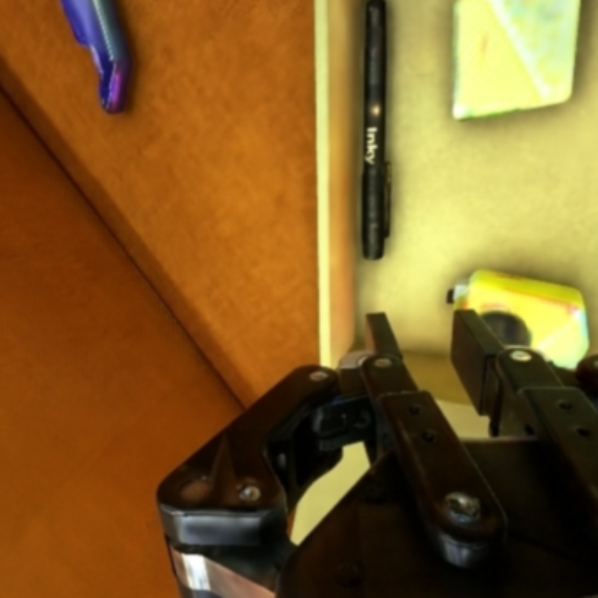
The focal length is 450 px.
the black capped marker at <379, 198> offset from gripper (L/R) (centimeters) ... left by 0.2
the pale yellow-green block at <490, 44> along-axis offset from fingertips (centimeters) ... 9.1
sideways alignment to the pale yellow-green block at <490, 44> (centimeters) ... right by 3.9
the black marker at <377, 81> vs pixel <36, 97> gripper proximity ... black marker at <377, 81>
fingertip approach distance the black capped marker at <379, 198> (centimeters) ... 12.2
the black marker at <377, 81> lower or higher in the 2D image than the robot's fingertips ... higher
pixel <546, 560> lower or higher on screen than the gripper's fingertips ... lower
